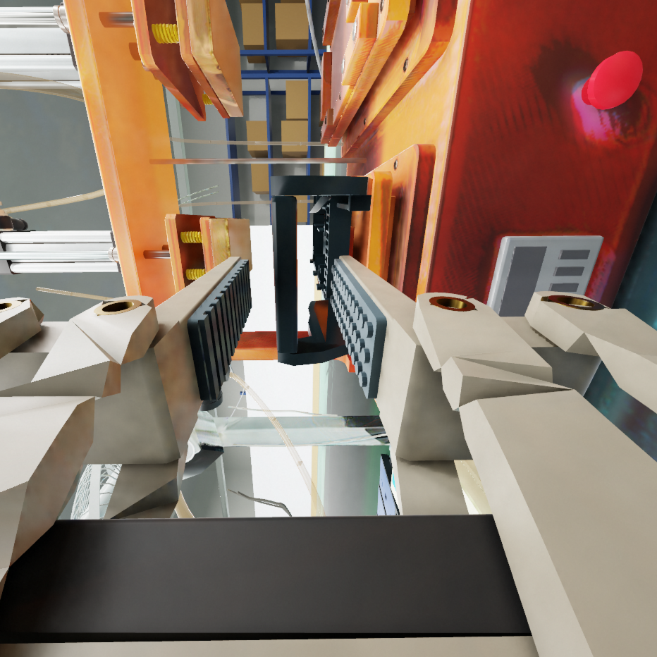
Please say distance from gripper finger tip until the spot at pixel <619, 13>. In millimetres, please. around 183 mm
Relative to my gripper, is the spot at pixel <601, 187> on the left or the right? right
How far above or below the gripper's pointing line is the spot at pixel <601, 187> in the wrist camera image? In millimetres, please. 36 mm up
